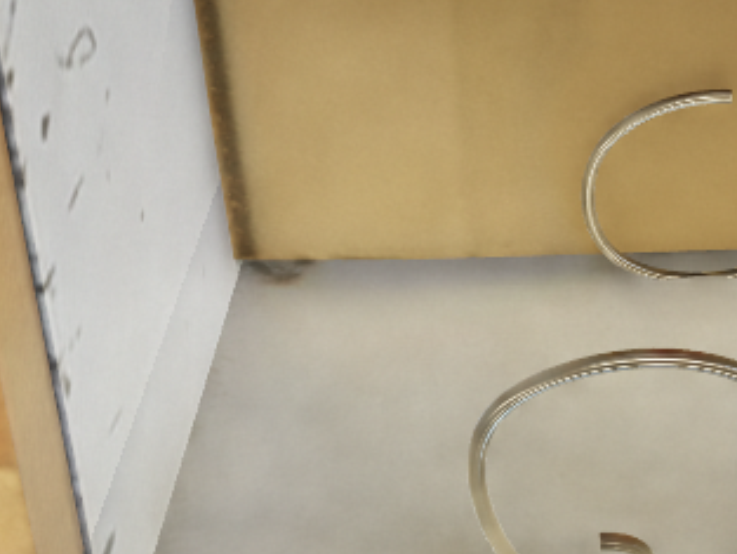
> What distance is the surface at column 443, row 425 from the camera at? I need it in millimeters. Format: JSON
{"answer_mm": 218}
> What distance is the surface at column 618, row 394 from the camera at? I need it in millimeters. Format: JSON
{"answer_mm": 221}
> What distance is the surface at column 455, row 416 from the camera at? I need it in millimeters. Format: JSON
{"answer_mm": 220}
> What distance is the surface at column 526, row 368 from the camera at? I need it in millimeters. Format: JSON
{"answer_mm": 228}
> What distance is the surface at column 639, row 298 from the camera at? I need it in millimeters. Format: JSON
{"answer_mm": 241}
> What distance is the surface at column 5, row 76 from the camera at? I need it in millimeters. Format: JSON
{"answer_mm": 147}
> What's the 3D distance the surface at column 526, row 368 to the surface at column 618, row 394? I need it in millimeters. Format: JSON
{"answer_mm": 14}
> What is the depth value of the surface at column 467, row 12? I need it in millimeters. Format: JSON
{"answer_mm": 219}
